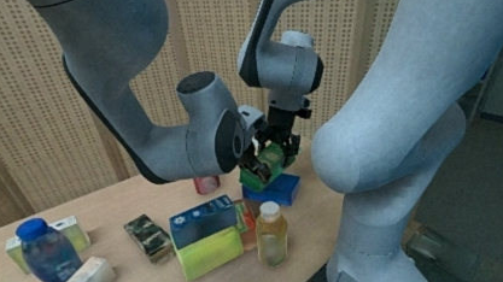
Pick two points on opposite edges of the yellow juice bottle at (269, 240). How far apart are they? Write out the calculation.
Actual size ≈ 6.5 cm
Edge pixels: (257, 240), (286, 240)
Apparent size = 286 − 257 = 29 px
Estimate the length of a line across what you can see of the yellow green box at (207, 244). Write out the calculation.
Actual size ≈ 13.1 cm
Edge pixels: (178, 256), (238, 233)
Apparent size = √((238 − 178)² + (256 − 233)²) = 64 px
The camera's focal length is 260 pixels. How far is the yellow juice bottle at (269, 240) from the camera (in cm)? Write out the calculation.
Depth = focal length × actual size ÷ apparent size = 260 × 6.5 ÷ 29 = 58.3 cm
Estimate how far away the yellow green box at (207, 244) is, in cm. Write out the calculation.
Depth = focal length × actual size ÷ apparent size = 260 × 13.1 ÷ 64 = 53.2 cm
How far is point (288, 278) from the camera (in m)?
0.569
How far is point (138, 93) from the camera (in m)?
1.446
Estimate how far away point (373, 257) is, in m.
0.442
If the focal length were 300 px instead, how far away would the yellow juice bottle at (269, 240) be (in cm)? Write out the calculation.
Depth = focal length × actual size ÷ apparent size = 300 × 6.5 ÷ 29 = 67.2 cm
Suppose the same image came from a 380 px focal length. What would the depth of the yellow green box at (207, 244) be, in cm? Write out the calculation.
Depth = focal length × actual size ÷ apparent size = 380 × 13.1 ÷ 64 = 77.8 cm
